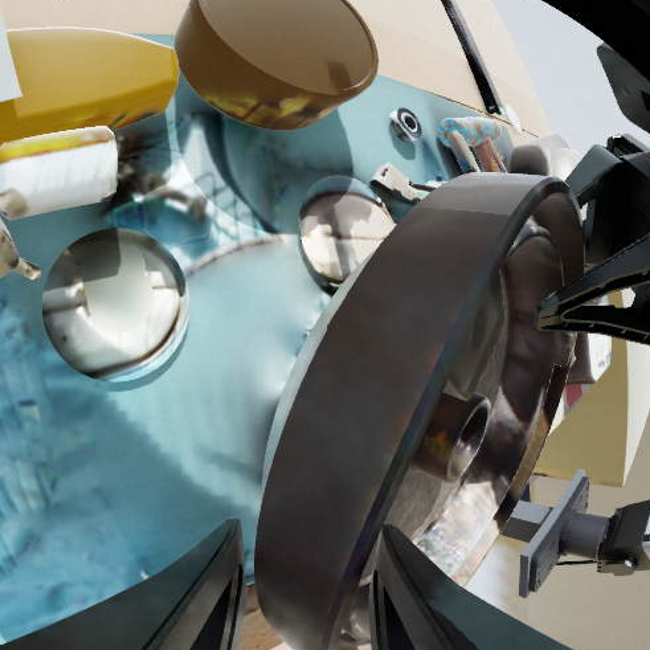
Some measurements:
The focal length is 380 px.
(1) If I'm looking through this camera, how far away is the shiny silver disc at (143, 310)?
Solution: ~6.1 inches.
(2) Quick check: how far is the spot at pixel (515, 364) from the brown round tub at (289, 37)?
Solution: ~8.2 inches.
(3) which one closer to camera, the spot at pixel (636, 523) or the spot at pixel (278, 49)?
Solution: The spot at pixel (278, 49).
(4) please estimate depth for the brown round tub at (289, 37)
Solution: ~6.2 inches.
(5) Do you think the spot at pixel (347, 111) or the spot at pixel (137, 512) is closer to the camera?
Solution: The spot at pixel (137, 512).
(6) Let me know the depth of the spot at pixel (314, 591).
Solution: ~2.1 inches.
